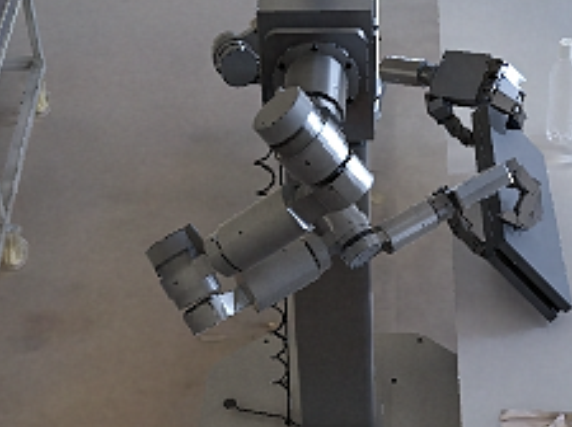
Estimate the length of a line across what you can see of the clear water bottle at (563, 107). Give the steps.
Physical size: about 17.5 cm
Edges: (561, 144), (566, 58)
Size in the image = sqrt((566 - 561)^2 + (144 - 58)^2) = 86 px
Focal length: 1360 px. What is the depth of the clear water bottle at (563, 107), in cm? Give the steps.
Depth = focal length * physical size / size in the image = 1360 * 17.5 / 86 = 276.7 cm
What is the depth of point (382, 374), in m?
2.78
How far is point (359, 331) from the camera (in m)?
2.49
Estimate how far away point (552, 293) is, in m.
2.20
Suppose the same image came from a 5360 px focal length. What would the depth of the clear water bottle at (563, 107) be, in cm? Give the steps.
Depth = focal length * physical size / size in the image = 5360 * 17.5 / 86 = 1090.7 cm
